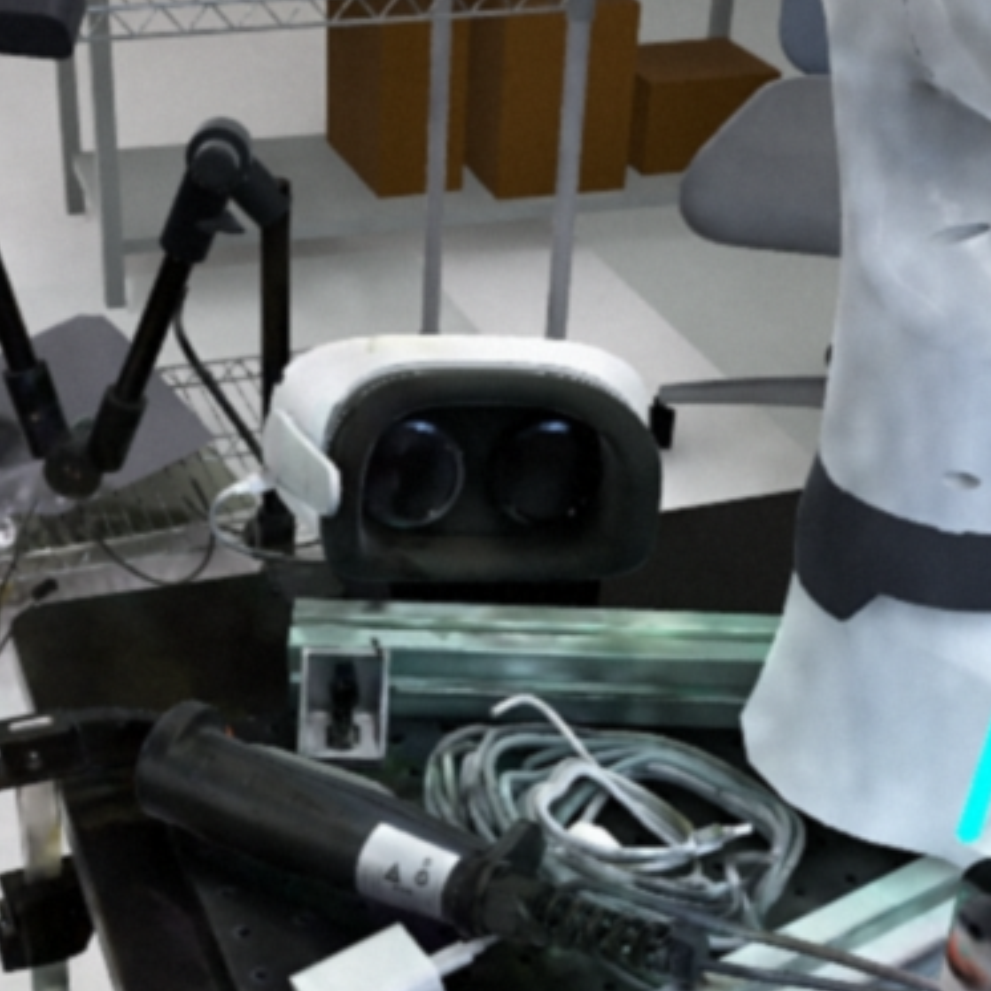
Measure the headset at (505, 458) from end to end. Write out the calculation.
Physical size ≈ 18.4 cm
Opposite edges: (263, 458), (660, 458)
Apparent size = 660 - 263 = 397 px
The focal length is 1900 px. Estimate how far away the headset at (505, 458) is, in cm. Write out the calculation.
Distance from the camera = focal length × physical size / apparent size = 1900 × 18.4 / 397 = 88.1 cm
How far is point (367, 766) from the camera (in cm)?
85.7
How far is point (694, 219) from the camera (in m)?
2.185
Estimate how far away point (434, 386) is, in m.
0.854
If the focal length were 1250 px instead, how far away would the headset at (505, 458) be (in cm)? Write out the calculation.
Distance from the camera = focal length × physical size / apparent size = 1250 × 18.4 / 397 = 57.9 cm
